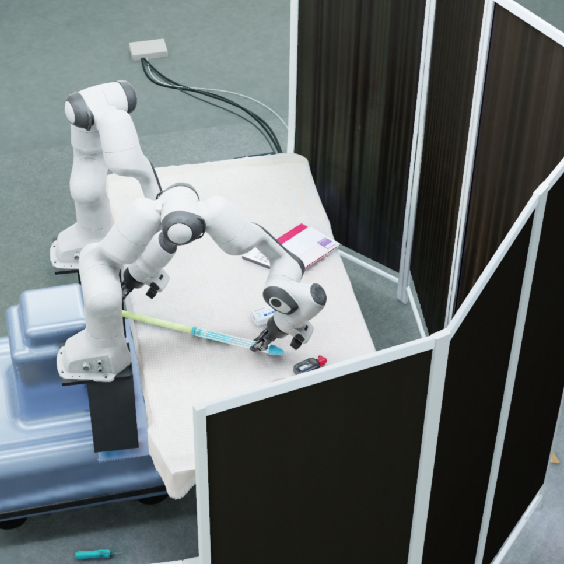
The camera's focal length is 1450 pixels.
Pixel (482, 207) lies at roughly 4.54 m from the camera.
In the real scene, pixel (111, 449) and pixel (354, 420) are separated by 1.63 m, point to point.
Looking through the camera, pixel (192, 333) is about 4.47 m away.
The estimated depth of pixel (383, 172) from the camera is 5.36 m.
In this image, the depth of pixel (111, 449) is roughly 4.58 m.
Relative to the camera, pixel (302, 539) sits at a depth of 3.34 m.
The camera is separated from pixel (354, 420) by 3.13 m.
